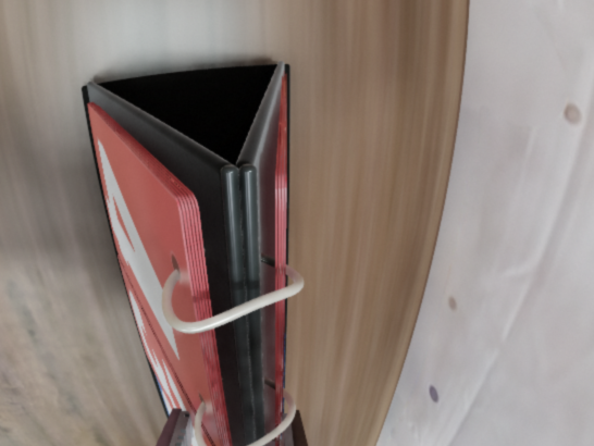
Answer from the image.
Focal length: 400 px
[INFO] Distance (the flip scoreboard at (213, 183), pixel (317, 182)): 19 cm
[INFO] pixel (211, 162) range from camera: 7 cm
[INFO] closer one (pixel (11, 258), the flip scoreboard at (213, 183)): the flip scoreboard at (213, 183)
